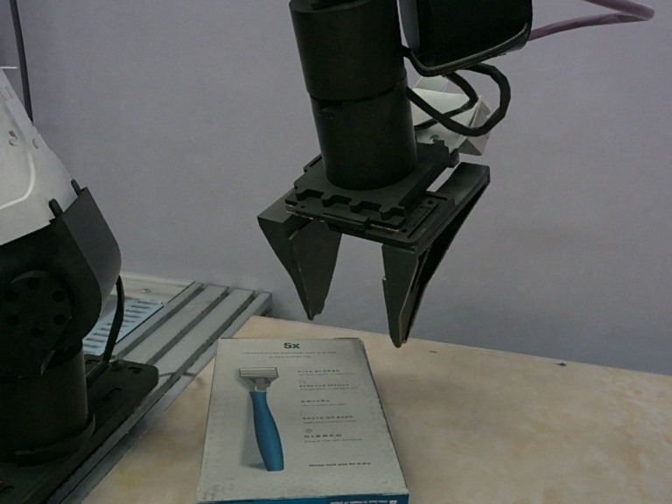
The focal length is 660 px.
What's the distance from my viewpoint to pixel (544, 29)? 45 centimeters
Is pixel (620, 108) further away from the camera than pixel (405, 201)? Yes
From where the camera stands, is pixel (371, 458) or pixel (333, 318) closer? Pixel (371, 458)
At what distance from the camera does pixel (53, 178) appear? 36 centimeters
